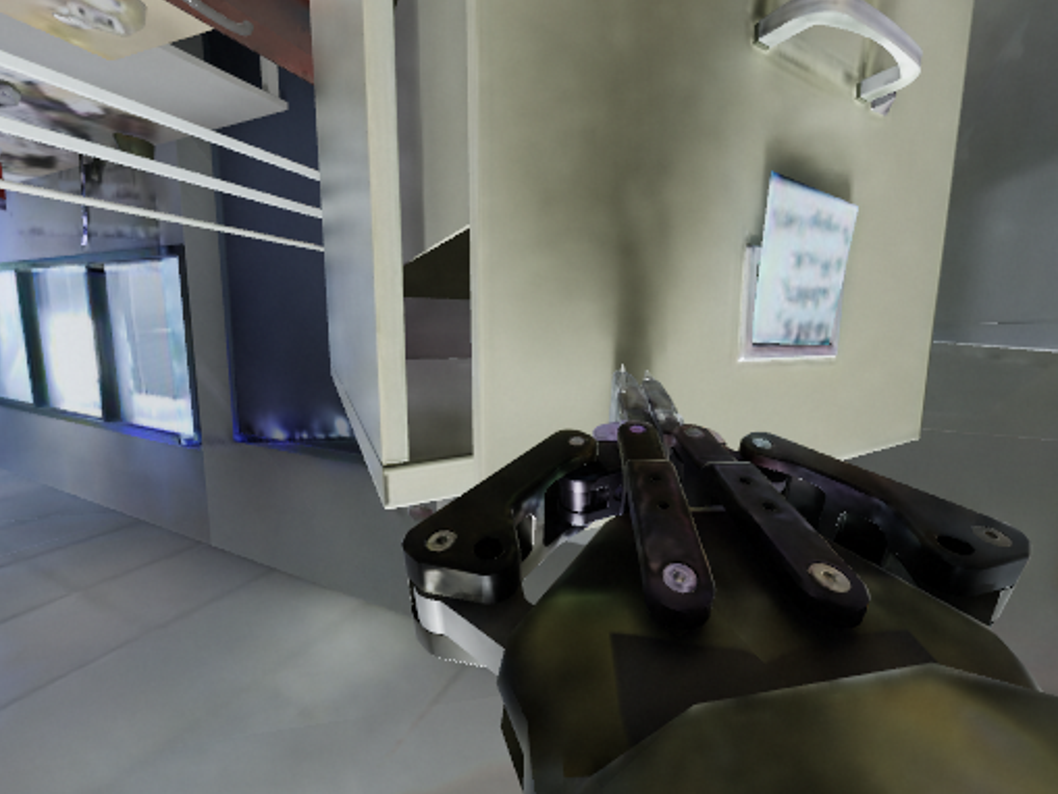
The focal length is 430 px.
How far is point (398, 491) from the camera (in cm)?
25.1
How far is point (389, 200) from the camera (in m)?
0.23
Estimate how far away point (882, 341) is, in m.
0.28
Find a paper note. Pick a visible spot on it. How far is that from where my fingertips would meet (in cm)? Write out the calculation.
Where the fingertips would meet: pixel (637, 406), depth ≈ 17.2 cm
Paper note: pixel (788, 256), depth ≈ 20.9 cm
Forward = object depth - fingertip depth = 20.9 - 17.2 = 3.7 cm
Right of the fingertips ≈ 8.2 cm
Down from the fingertips ≈ -7.1 cm
Straight-line distance = √(forward² + right² + down²) = √(3.7² + 8.2² + (-7.1)²) = 11.5 cm
